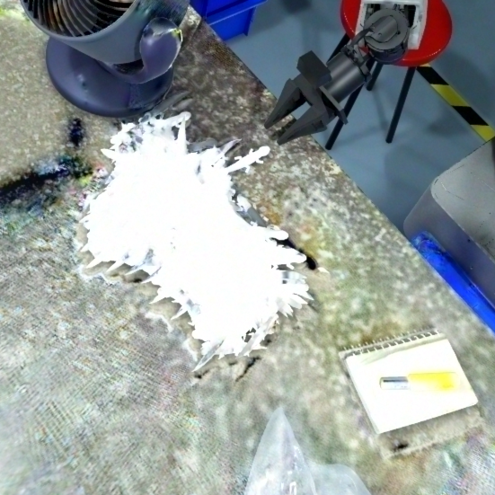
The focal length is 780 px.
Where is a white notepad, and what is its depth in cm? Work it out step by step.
Pixel: (437, 349)
Edges: (399, 344), (423, 420)
Size in pixels = √((423 - 399)² + (420 - 344)²) = 80 px
Physical size ≈ 10.5 cm
Depth = focal length × physical size / size in pixels = 780 × 10.5 / 80 = 102.4 cm
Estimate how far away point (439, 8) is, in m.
1.853
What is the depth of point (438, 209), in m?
1.810
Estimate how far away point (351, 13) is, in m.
1.791
